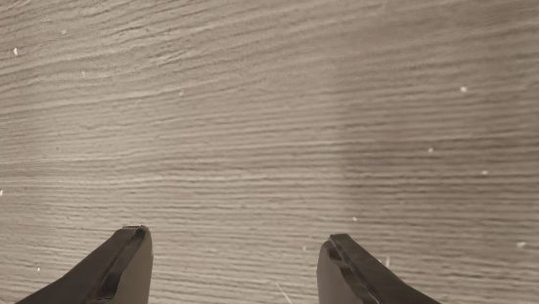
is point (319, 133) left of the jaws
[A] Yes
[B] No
[B]
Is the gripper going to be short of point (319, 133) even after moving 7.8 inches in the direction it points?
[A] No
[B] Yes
[A]
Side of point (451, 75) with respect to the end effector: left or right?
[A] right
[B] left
[A]
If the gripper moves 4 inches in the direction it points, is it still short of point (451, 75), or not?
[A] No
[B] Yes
[A]
